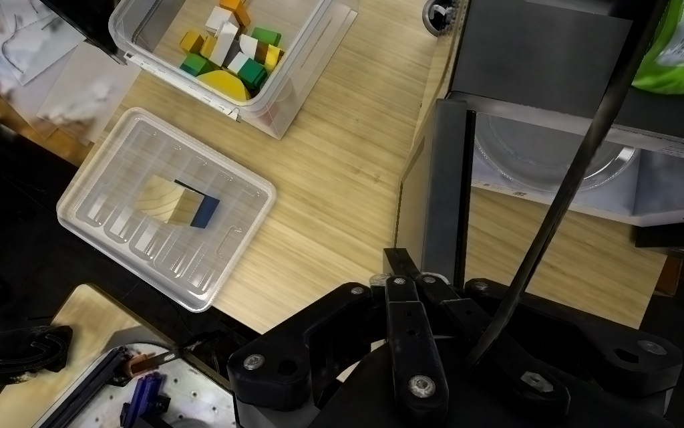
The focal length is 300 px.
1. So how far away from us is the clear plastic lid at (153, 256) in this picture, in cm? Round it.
49
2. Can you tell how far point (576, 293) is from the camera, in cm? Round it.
45
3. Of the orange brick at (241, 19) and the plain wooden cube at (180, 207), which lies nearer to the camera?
plain wooden cube
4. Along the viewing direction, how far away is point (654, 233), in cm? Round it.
41
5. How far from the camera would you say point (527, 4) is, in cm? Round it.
24
